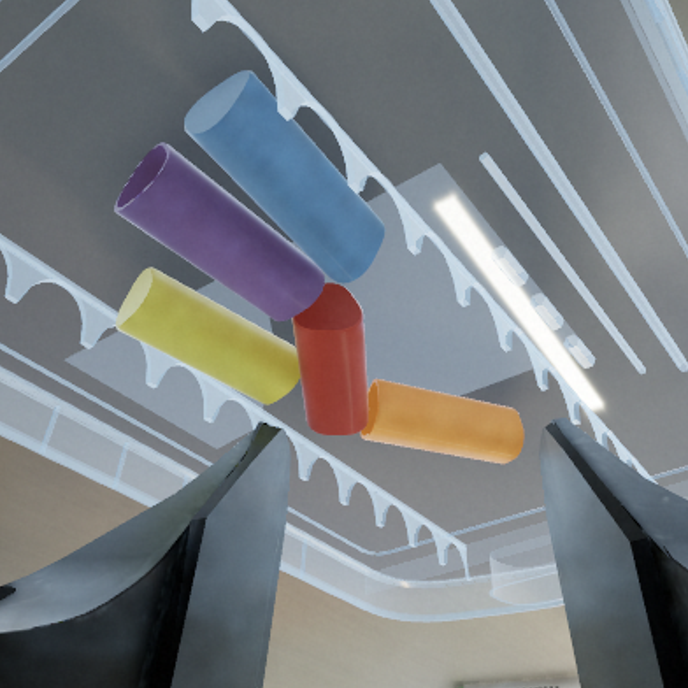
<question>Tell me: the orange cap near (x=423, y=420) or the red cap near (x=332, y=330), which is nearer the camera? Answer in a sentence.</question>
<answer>Between the orange cap near (x=423, y=420) and the red cap near (x=332, y=330), the lens is nearest to the red cap.</answer>
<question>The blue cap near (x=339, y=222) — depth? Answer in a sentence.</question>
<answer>The blue cap near (x=339, y=222) lies at roughly 108 millimeters from the camera.</answer>
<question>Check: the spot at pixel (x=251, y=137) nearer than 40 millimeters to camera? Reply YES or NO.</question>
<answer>NO.</answer>
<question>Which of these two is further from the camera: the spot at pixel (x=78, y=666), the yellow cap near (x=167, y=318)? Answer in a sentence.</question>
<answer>Comparing the yellow cap near (x=167, y=318) and the spot at pixel (x=78, y=666), the more distant object is the yellow cap near (x=167, y=318).</answer>
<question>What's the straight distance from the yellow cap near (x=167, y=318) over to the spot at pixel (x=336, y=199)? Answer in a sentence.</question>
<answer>The real-world distance between the yellow cap near (x=167, y=318) and the spot at pixel (x=336, y=199) is approximately 38 millimeters.</answer>
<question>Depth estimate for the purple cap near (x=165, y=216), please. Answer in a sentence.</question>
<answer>The estimated depth of the purple cap near (x=165, y=216) from the camera is 107 millimeters.</answer>
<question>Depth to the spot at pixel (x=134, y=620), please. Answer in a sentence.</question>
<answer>The estimated depth of the spot at pixel (x=134, y=620) from the camera is 80 millimeters.</answer>
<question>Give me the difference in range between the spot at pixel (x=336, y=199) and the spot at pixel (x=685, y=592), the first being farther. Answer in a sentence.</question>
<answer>Relative to the spot at pixel (x=685, y=592), the spot at pixel (x=336, y=199) is further back by 32 millimeters.</answer>
